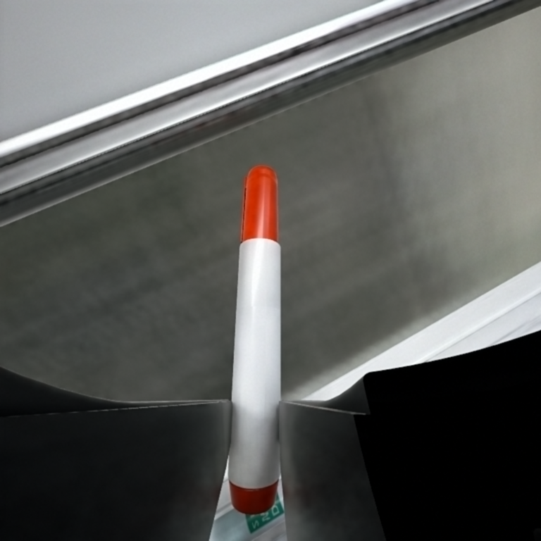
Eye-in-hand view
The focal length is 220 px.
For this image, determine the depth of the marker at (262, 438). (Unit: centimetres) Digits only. 7.1
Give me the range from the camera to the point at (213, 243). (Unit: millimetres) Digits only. 408
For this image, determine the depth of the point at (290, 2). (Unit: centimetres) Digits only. 9.8
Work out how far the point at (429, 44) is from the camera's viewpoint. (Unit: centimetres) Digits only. 11.8
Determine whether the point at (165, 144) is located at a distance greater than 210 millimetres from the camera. No
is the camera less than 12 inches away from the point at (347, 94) No
